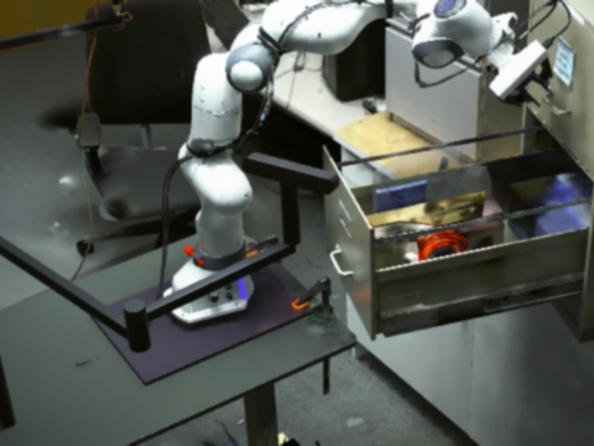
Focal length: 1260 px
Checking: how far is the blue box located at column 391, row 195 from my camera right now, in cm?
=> 295
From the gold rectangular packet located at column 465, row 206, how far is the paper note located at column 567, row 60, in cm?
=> 44
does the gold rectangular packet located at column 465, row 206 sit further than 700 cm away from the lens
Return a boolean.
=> false
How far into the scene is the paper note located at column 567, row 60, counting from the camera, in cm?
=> 270
